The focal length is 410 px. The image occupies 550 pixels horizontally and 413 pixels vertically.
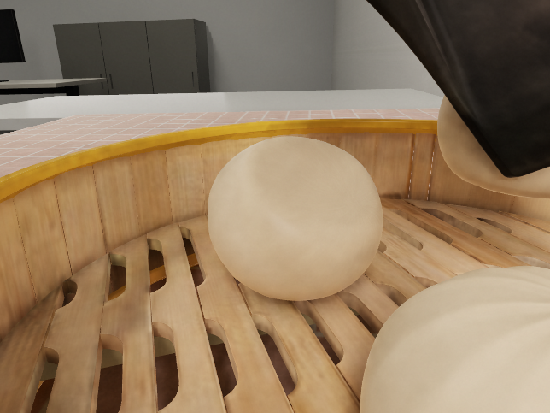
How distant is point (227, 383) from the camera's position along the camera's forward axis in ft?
0.415

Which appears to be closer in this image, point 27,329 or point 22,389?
point 22,389

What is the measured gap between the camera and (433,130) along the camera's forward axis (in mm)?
193

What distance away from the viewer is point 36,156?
442mm

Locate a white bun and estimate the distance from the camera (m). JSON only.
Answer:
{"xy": [300, 219], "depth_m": 0.102}

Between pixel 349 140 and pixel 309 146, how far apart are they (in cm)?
8.4

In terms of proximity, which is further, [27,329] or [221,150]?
[221,150]

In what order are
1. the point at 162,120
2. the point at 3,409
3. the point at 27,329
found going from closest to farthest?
1. the point at 3,409
2. the point at 27,329
3. the point at 162,120

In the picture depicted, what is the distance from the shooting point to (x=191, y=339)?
0.105 metres

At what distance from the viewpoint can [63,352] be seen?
0.101m

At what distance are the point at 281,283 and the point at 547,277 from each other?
60mm

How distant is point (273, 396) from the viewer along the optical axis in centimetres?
8.7

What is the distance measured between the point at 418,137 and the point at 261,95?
106.9 cm

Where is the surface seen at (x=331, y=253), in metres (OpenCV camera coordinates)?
(0.014, 0.012, 0.102)

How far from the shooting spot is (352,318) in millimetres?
113

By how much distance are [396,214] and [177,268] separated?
4.06 inches

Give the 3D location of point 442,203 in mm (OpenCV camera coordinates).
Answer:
(82, -2, 202)

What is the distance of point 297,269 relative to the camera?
10.3 cm
